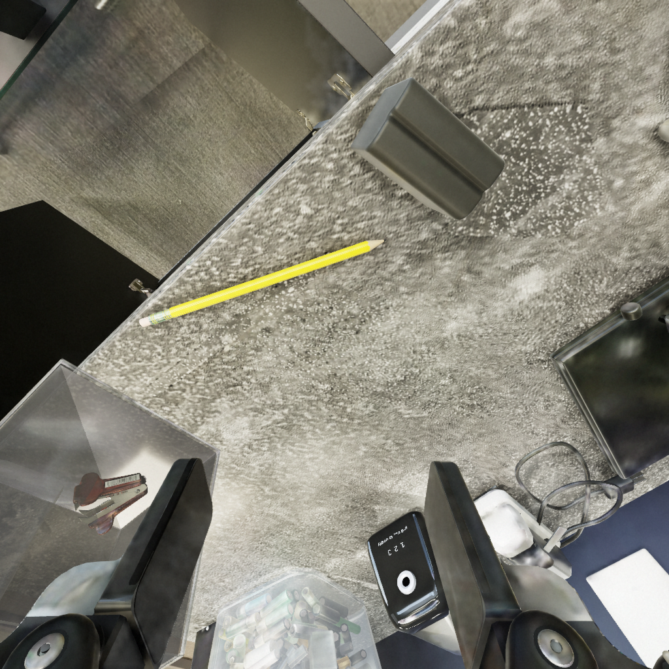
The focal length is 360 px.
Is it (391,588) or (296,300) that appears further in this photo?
(391,588)

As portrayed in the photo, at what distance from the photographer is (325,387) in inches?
12.67

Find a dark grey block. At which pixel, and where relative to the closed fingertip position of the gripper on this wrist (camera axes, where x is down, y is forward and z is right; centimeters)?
[452,170], offset (-12.7, 8.8, 6.8)

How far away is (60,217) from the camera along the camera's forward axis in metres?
0.87

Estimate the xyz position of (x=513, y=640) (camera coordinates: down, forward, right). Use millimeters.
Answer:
(46, 54, 27)

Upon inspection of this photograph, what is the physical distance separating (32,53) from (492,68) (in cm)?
99.6

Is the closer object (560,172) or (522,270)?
(560,172)

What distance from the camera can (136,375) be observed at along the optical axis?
11.31 inches

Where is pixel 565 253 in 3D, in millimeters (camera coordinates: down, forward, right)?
(-67, 293, 189)

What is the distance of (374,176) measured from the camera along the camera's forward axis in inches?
9.53

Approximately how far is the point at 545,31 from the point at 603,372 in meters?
0.28

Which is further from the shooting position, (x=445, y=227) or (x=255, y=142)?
(x=255, y=142)

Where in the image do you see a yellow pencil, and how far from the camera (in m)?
[208,298], 0.259 m

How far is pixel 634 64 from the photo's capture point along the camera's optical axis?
0.765 ft

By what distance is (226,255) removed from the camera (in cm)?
25.2

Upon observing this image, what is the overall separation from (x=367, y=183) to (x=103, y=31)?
3.214 feet

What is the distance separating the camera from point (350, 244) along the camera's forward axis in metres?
0.26

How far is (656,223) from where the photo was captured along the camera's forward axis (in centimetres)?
29.3

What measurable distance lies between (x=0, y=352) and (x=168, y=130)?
67.9 cm
